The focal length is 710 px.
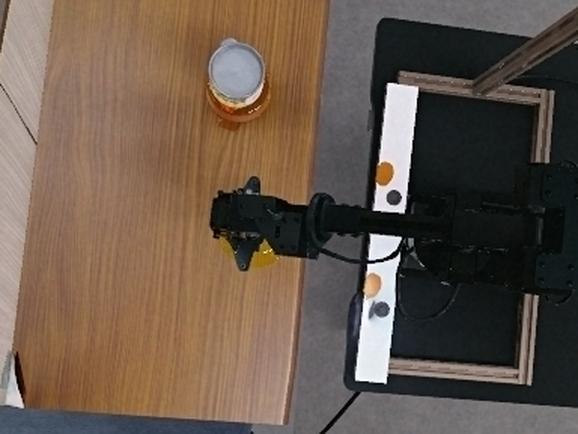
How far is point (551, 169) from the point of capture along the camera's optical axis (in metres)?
0.545

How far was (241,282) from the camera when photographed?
914 millimetres

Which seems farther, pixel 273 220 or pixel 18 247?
pixel 18 247

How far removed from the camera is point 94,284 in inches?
35.45

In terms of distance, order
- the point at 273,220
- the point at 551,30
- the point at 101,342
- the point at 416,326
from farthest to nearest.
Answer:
the point at 416,326
the point at 101,342
the point at 551,30
the point at 273,220

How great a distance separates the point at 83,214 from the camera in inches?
35.56

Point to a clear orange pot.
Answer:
(229,118)

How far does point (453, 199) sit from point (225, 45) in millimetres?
318

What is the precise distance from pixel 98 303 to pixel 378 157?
411 mm

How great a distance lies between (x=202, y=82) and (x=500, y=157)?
422mm

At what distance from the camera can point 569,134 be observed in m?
0.998

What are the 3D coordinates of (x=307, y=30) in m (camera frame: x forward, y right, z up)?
(0.936, 0.025, 0.244)

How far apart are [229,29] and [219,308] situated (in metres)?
0.359

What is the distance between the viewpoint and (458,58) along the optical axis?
991 millimetres

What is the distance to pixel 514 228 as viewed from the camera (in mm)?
554

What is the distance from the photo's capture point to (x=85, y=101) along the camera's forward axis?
910mm

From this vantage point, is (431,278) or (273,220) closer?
(273,220)

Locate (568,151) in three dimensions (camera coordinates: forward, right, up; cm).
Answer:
(99.7, 39.6, 9.3)
